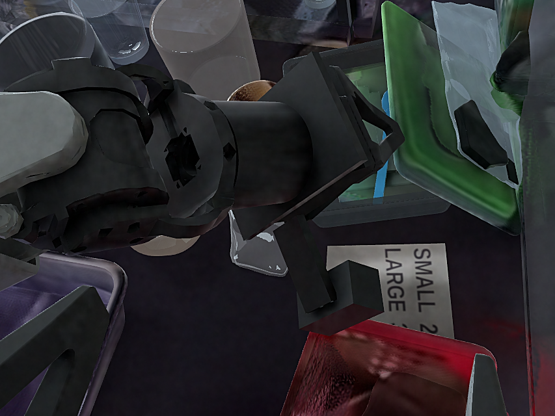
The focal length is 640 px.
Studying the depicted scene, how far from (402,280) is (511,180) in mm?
112

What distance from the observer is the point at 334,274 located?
33.3 centimetres

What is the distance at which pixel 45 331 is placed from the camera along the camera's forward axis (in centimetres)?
13.8

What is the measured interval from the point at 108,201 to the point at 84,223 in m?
0.013

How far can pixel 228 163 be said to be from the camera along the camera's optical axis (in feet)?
0.971

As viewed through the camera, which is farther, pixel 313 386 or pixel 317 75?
pixel 313 386

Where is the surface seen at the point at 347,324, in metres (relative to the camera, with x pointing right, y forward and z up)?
(0.037, 0.340, -0.062)

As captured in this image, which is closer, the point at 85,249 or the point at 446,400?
the point at 85,249

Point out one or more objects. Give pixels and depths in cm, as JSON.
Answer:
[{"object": "green box lid", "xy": [416, 88], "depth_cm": 47.0}]

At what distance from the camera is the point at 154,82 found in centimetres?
30.7

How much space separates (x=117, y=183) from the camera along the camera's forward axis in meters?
0.246

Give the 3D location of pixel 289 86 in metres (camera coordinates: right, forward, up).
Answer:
(0.006, 0.348, 0.066)

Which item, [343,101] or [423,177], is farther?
[423,177]

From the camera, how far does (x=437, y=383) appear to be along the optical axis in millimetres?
429

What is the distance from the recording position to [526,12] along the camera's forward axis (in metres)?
0.482

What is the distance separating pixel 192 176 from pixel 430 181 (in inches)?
7.06

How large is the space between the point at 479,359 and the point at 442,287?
37.0 cm

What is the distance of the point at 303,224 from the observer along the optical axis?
0.335 m
